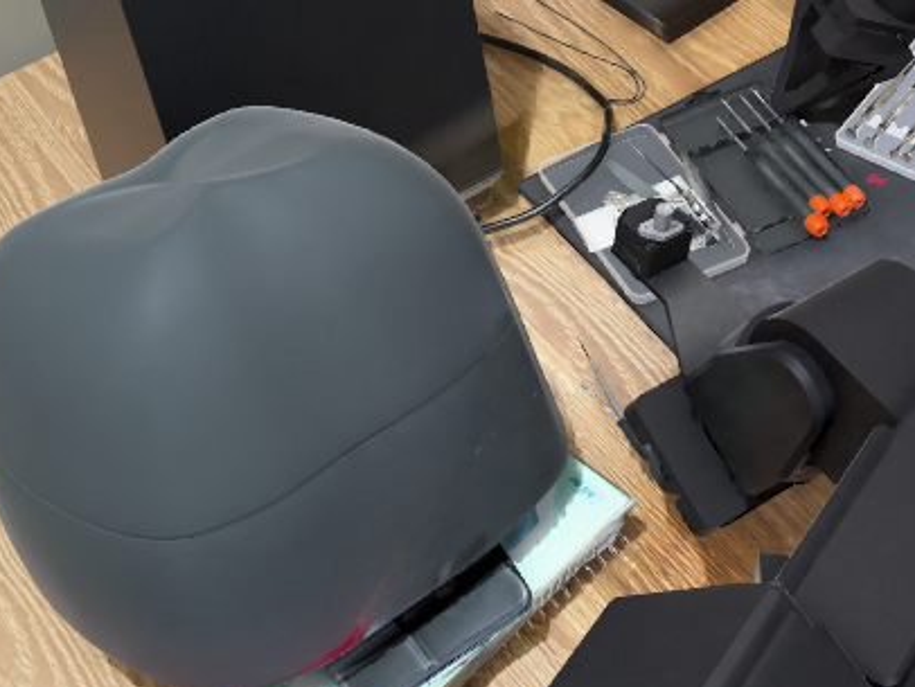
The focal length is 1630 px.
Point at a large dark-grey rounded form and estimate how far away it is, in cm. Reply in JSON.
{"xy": [343, 377], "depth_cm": 64.9}
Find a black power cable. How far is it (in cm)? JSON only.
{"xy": [530, 212], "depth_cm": 93.3}
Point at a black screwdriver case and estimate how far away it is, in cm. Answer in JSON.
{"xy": [735, 194], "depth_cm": 95.2}
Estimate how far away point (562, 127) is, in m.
1.005
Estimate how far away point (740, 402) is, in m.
0.647
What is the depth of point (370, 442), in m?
0.663
